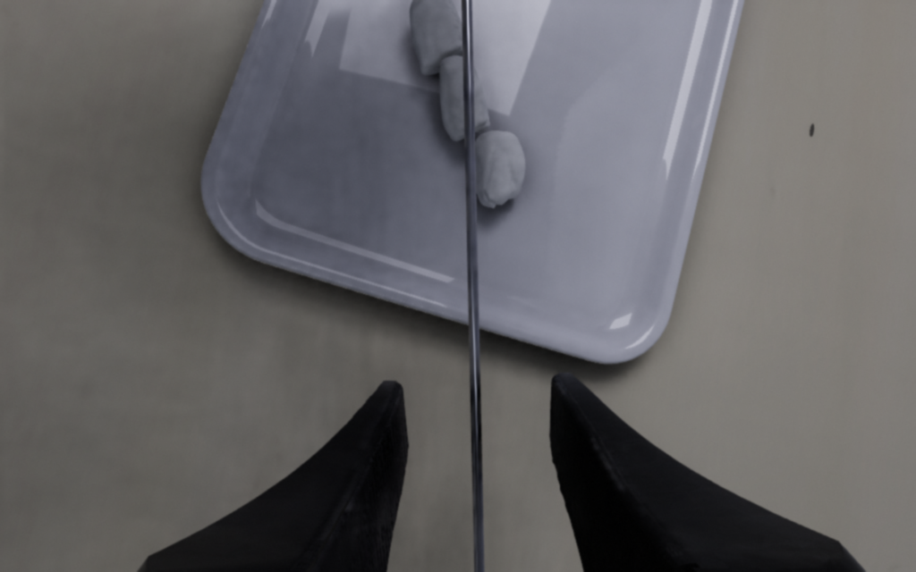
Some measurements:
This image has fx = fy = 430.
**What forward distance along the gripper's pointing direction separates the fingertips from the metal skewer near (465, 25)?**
19 mm

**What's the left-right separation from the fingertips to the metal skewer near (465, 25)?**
left by 4 mm

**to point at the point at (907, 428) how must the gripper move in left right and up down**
right by 224 mm; down by 74 mm

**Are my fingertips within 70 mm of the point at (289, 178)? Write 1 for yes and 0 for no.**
0

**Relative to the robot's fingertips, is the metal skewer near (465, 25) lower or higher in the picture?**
higher

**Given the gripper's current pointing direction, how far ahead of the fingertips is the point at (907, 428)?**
84 mm

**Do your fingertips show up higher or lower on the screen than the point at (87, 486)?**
higher

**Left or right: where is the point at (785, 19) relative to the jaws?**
right

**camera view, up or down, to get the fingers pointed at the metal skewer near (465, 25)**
up

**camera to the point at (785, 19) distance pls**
223 mm

